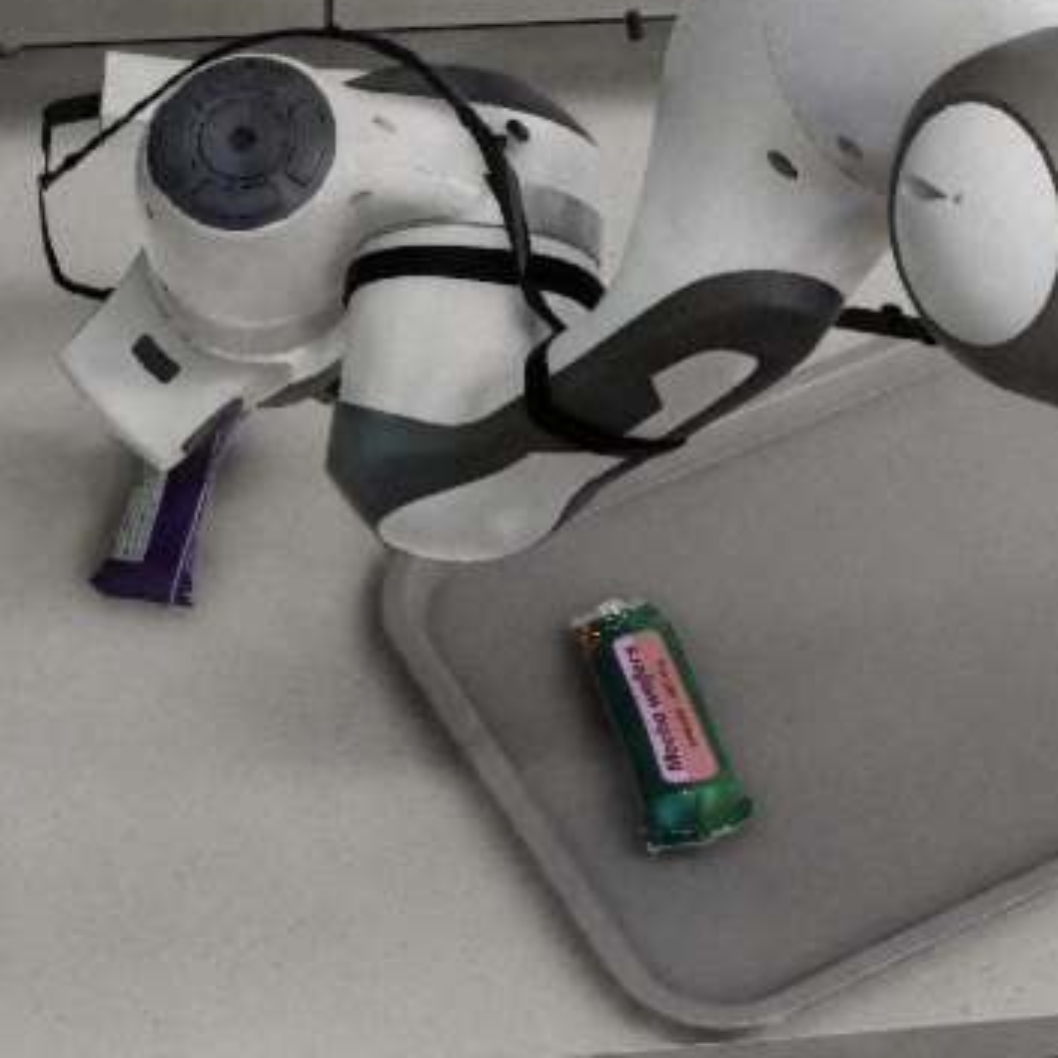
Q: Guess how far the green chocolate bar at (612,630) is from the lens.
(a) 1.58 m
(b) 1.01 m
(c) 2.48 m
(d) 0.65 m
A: (a) 1.58 m
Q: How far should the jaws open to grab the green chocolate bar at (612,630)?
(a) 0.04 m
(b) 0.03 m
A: (a) 0.04 m
